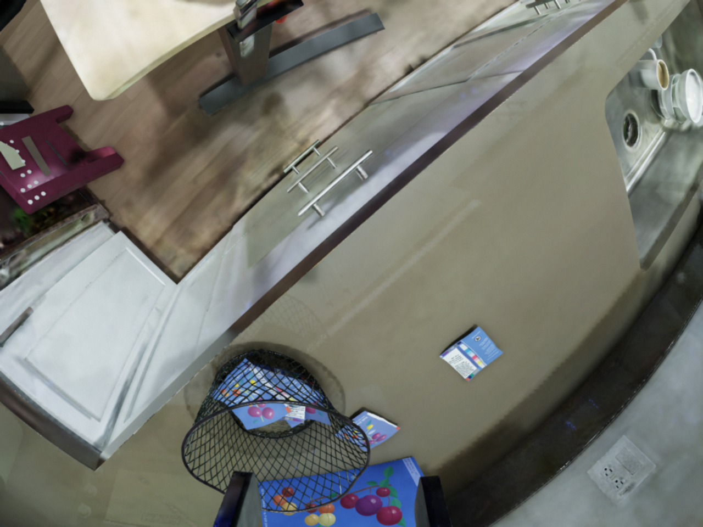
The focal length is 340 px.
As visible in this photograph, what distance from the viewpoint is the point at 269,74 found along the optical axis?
0.970 metres

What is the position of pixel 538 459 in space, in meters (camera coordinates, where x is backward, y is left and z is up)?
(-0.555, -0.385, -0.403)

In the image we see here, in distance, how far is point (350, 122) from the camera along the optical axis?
1.028 m

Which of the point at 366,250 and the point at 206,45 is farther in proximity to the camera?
the point at 206,45

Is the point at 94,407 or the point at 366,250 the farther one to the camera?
the point at 94,407

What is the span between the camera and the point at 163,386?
445 millimetres

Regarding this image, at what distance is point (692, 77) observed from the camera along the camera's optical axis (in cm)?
51.1

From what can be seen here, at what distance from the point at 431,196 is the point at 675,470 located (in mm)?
675

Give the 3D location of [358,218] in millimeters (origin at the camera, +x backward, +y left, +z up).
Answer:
(-356, -8, 47)

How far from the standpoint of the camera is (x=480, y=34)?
33.36 inches

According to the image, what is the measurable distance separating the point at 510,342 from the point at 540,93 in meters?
0.345

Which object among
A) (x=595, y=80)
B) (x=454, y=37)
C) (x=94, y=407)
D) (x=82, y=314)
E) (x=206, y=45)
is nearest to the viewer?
(x=595, y=80)

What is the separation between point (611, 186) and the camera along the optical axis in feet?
1.365

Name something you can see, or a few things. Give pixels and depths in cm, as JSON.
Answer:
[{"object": "maroon step stool", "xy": [48, 173], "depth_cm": 66.6}, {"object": "waste basket", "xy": [197, 422], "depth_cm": 24.7}, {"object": "white bowl", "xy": [692, 100], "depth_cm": 55.1}]

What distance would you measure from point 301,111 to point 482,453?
1138mm

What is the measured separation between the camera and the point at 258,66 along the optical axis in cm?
76.7

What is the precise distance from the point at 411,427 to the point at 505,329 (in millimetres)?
201

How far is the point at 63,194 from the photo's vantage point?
720 mm
